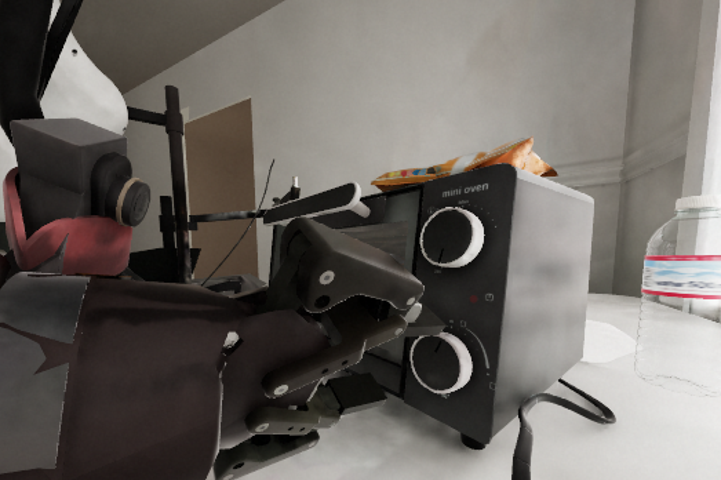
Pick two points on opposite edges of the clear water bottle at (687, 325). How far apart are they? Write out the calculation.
True size ≈ 18.1 cm
Edges: (680, 391), (701, 207)
Size in the image = √((701 − 680)² + (391 − 207)²) = 185 px
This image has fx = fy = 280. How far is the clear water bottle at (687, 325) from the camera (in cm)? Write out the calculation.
Distance from the camera = focal length × true size ÷ size in the image = 280 × 18.1 ÷ 185 = 27.4 cm
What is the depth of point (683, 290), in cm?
26.8
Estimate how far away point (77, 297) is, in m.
0.072
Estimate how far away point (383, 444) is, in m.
0.214
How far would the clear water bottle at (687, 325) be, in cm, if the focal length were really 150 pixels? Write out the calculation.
Distance from the camera = focal length × true size ÷ size in the image = 150 × 18.1 ÷ 185 = 14.7 cm
